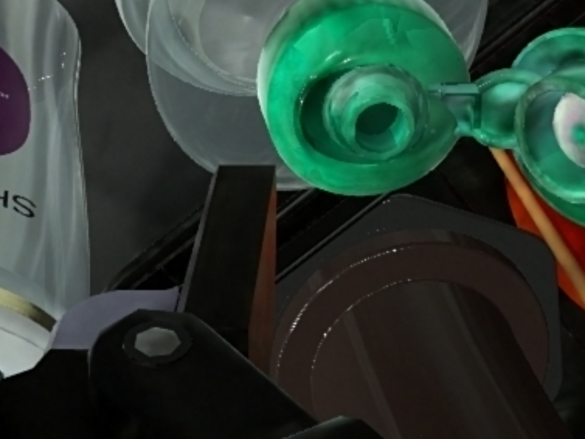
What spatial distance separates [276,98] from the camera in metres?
0.18

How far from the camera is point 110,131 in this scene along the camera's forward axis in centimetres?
42.0

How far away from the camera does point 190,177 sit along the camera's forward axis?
1.418ft

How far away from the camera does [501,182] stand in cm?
43.0

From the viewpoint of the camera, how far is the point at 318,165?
0.19 metres

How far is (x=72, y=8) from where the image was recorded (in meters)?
0.40

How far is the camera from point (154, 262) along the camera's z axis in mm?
386

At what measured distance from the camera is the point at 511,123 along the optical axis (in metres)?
0.19

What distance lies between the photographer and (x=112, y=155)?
0.42m
